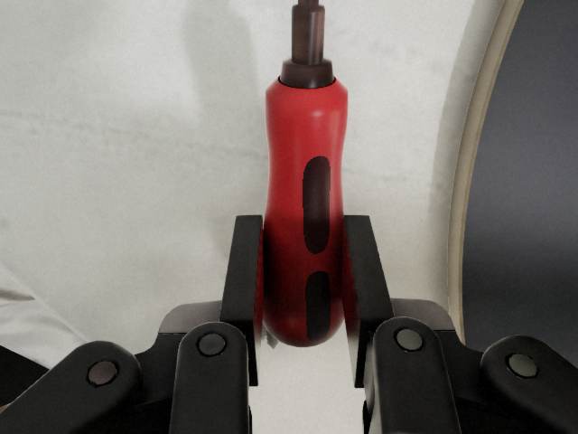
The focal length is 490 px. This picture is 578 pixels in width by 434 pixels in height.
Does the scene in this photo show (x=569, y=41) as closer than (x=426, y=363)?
No

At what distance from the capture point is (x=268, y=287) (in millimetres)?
128

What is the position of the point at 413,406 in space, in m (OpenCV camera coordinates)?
(0.019, 0.029, 0.074)

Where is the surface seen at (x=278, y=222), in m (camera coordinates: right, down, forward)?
(-0.003, 0.001, 0.117)

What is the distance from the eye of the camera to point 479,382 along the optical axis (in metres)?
0.086

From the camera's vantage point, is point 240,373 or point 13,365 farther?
point 13,365

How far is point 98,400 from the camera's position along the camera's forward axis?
77 millimetres

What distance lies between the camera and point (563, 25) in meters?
0.134

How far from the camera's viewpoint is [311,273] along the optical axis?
0.399 feet

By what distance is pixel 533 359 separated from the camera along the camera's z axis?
0.083 metres

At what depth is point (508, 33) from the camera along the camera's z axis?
0.135 meters

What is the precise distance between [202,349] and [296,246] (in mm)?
41

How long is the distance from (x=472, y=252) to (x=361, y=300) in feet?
0.229

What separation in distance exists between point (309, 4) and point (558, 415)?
83mm

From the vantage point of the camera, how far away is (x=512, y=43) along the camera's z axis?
0.445 feet

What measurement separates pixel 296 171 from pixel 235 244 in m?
0.023

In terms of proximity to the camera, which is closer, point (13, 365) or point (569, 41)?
point (569, 41)
